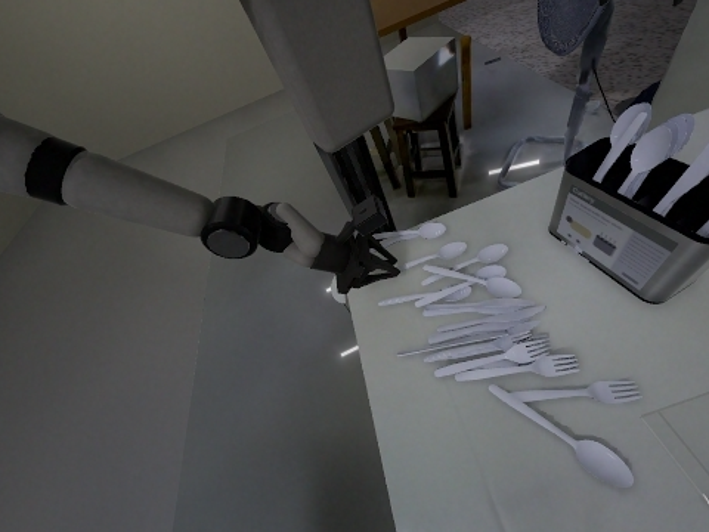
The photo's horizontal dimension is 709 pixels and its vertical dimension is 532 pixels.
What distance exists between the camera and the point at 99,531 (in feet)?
4.026

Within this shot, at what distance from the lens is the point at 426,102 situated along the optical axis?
123.6 centimetres

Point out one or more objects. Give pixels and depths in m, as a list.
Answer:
- stool (448, 142): 1.309 m
- white plastic fork (539, 365): 0.330 m
- pedestal fan (579, 11): 0.818 m
- white plastic spoon (458, 247): 0.478 m

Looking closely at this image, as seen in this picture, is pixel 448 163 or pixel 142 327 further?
pixel 142 327

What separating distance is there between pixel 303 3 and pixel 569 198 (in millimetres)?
445

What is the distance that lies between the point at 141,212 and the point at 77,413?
1873 millimetres

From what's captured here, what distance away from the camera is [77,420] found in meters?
1.597

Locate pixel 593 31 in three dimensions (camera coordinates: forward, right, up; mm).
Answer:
(936, 870, 849)

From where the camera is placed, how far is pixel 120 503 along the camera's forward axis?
4.137 feet

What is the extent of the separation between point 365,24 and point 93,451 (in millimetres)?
1942

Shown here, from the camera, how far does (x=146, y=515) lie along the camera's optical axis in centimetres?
119.3

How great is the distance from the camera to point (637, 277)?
1.049 feet

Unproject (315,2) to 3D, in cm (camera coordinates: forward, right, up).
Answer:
(40.2, -4.7, 36.0)

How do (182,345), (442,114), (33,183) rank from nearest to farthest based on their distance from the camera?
(33,183)
(442,114)
(182,345)

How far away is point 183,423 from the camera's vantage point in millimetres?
1363

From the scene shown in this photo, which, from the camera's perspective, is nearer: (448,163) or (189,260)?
(448,163)

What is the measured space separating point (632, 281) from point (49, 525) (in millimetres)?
2095

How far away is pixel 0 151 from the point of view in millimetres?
291
